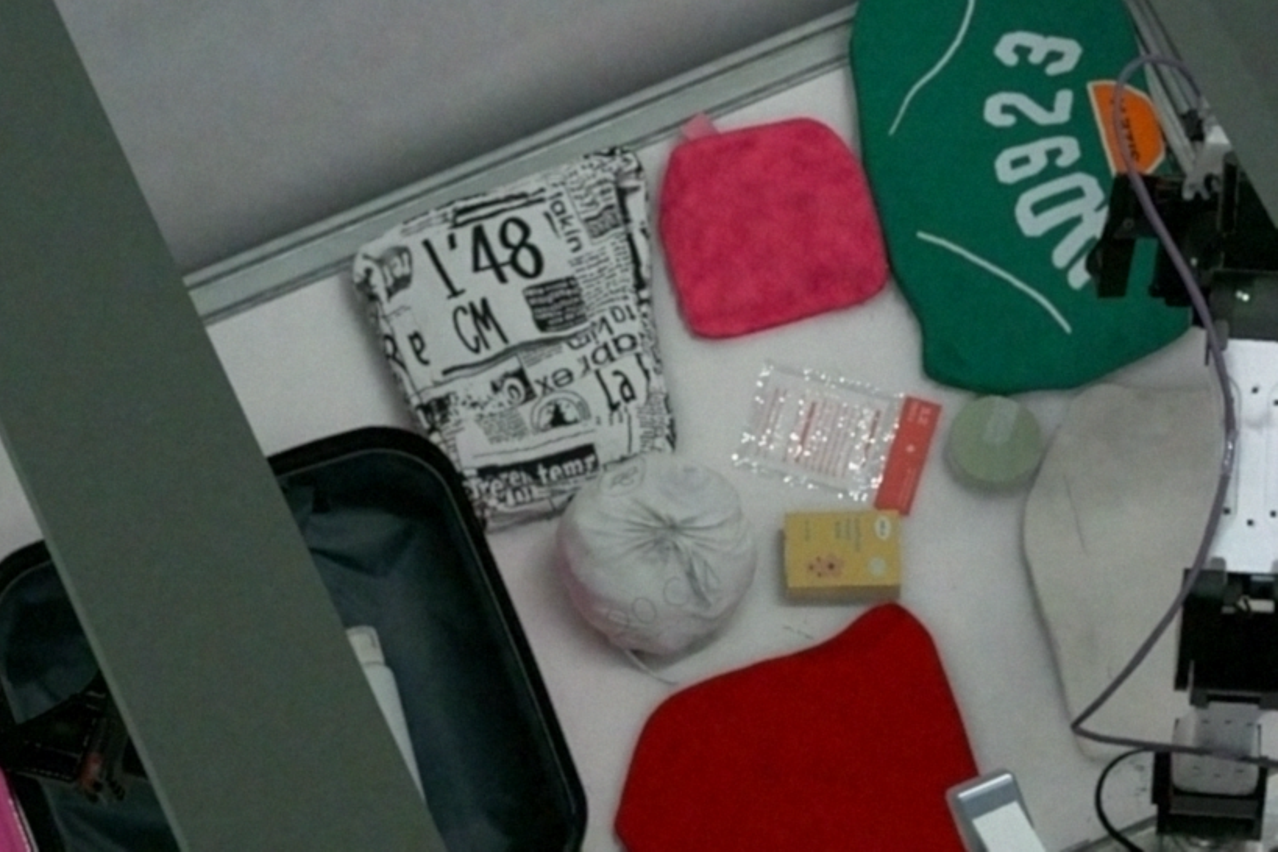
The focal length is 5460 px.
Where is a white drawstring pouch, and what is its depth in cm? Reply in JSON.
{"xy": [685, 525], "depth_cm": 435.1}
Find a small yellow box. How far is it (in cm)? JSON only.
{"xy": [843, 546], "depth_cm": 441.7}
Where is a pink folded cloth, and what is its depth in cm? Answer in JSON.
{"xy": [754, 255], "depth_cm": 454.1}
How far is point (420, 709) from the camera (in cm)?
438.4
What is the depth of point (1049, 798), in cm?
435.5
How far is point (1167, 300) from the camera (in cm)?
416.3
